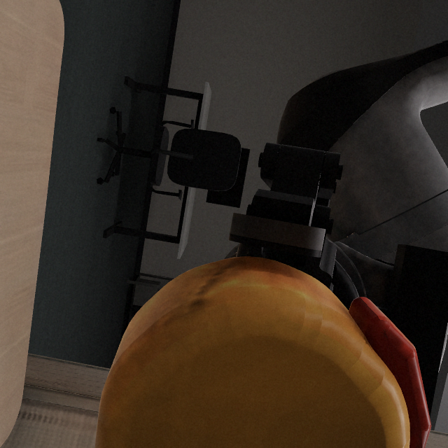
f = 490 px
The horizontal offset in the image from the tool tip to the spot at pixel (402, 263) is 88 mm to the right.
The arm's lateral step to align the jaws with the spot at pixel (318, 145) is 63 mm to the right.
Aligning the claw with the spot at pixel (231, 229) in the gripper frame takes 2 mm to the right and 33 mm up.
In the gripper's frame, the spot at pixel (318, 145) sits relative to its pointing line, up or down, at 49 mm up.
